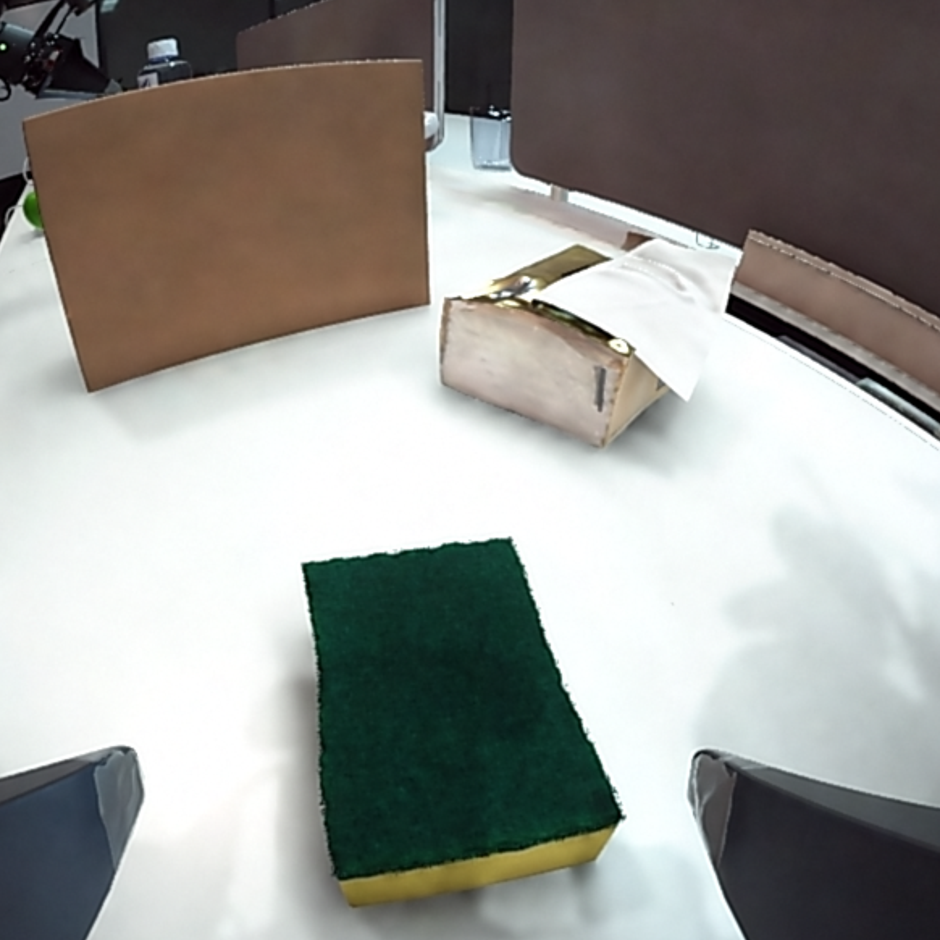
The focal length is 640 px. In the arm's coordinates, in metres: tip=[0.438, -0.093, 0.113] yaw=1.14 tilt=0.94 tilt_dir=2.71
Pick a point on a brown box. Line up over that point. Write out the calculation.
Brown box: pixel (291, 163)
Where the gripper would land: (422, 924)
Error right in the picture ≈ -0.082 m
Error up in the picture ≈ 0.351 m
Picture right, in the arm's axes = (cos(yaw), sin(yaw)) = (cos(1.14), sin(1.14)) = (0.418, 0.909)
Picture up, in the arm's axes = (-sin(yaw), cos(yaw)) = (-0.909, 0.418)
Move = error right * picture right + error up * picture up = -0.082 * (0.418, 0.909) + 0.351 * (-0.909, 0.418) = (-0.353, 0.072) m
New position = tip + move = (0.438, -0.093) + (-0.353, 0.072) = (0.085, -0.021) m
Length of the move = sqrt((-0.353)^2 + 0.072^2) = 0.360 m
Lined up already (within 0.02 m)? 0.360 >= 0.02, so no
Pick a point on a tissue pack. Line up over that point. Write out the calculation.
Tissue pack: pixel (499, 339)
Where the gripper would land: (422, 924)
Error right in the picture ≈ 0.035 m
Error up in the picture ≈ 0.250 m
Picture right, in the arm's axes = (cos(yaw), sin(yaw)) = (cos(1.14), sin(1.14)) = (0.418, 0.909)
Picture up, in the arm's axes = (-sin(yaw), cos(yaw)) = (-0.909, 0.418)
Move = error right * picture right + error up * picture up = 0.035 * (0.418, 0.909) + 0.250 * (-0.909, 0.418) = (-0.213, 0.136) m
New position = tip + move = (0.438, -0.093) + (-0.213, 0.136) = (0.225, 0.043) m
Length of the move = sqrt((-0.213)^2 + 0.136^2) = 0.253 m
Lined up already (within 0.02 m)? 0.253 >= 0.02, so no
